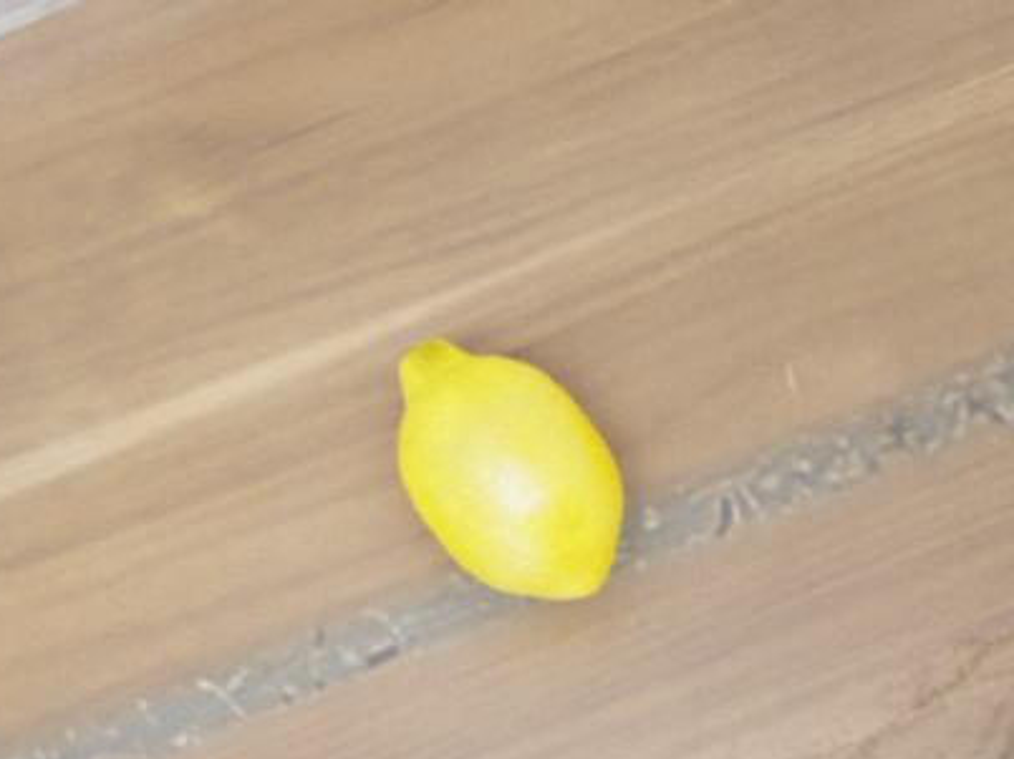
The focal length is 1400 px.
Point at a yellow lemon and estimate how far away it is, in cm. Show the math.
Location: (483, 503)
Edges: (510, 358), (510, 592)
Apparent span = 592 − 358 = 234 px
Real span ≈ 6.7 cm
Distance = focal length × real span ÷ apparent span = 1400 × 6.7 ÷ 234 = 40.1 cm
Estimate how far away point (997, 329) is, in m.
0.432
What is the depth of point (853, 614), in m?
0.411
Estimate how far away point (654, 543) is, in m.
0.428
